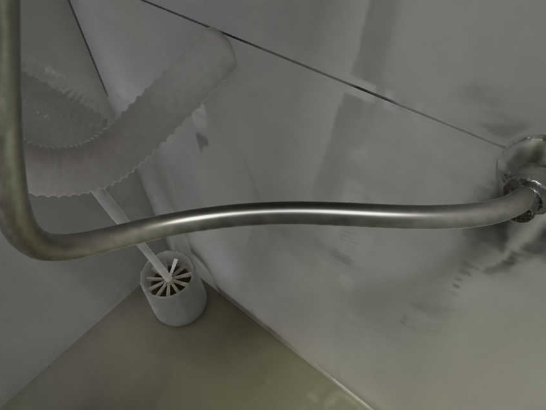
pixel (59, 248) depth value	18 cm
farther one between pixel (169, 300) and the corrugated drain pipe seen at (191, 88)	pixel (169, 300)
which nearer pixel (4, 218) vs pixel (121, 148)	pixel (4, 218)
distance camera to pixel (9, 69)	12 cm
